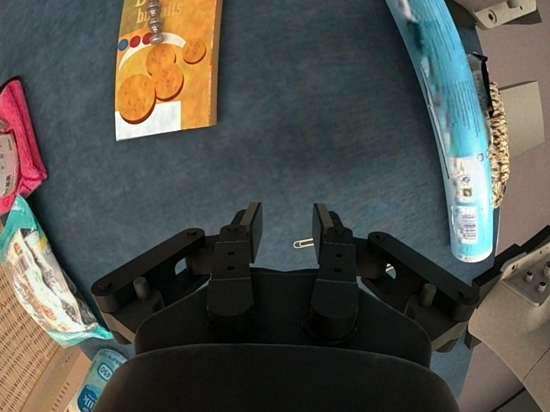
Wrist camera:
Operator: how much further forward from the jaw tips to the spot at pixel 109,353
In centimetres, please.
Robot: ~4.6 cm.
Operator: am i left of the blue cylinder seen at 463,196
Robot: Yes.
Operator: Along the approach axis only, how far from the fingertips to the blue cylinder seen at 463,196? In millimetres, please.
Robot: ~52 mm.
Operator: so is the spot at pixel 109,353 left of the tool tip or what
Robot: Yes.
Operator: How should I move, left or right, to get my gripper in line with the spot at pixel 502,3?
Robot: Right.
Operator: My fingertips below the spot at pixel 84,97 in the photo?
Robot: Yes.
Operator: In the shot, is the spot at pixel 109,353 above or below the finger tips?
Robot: Below.
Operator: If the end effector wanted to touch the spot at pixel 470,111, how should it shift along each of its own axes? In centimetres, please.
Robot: 15.3 cm to the right, then 7.7 cm up, then 4.2 cm forward.
